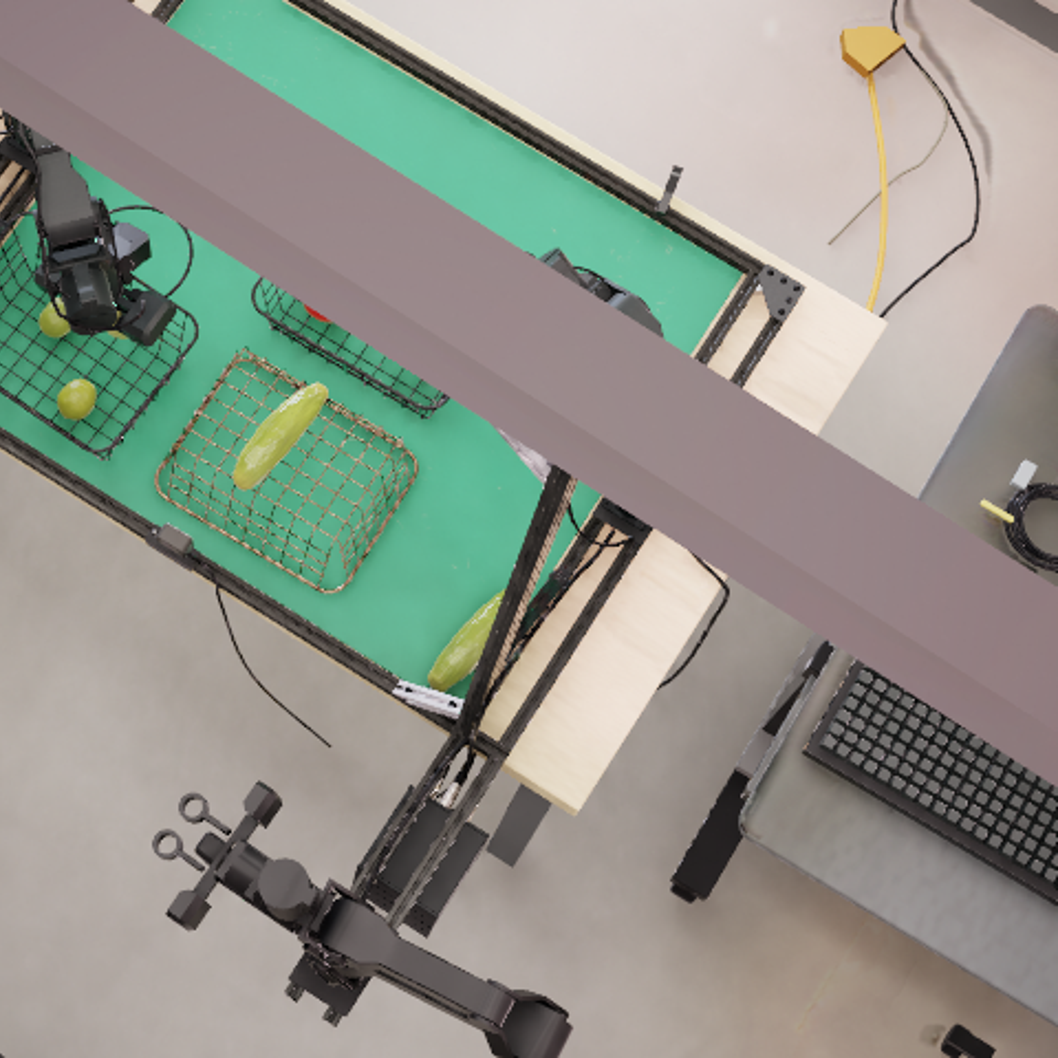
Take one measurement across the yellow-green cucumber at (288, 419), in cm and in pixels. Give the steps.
Actual span ~ 16.5 cm
Endpoints: (236, 486), (318, 383)
Span in the image = sqrt((318 - 236)**2 + (486 - 383)**2) = 132 px
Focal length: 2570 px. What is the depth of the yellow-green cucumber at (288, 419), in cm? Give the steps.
Distance = focal length * actual span / span in the image = 2570 * 16.5 / 132 = 321.2 cm
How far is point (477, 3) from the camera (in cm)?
435.5
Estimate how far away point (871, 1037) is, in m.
3.86
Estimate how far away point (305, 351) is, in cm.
334.5
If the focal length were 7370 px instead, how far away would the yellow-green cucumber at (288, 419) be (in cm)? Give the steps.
Distance = focal length * actual span / span in the image = 7370 * 16.5 / 132 = 921.2 cm
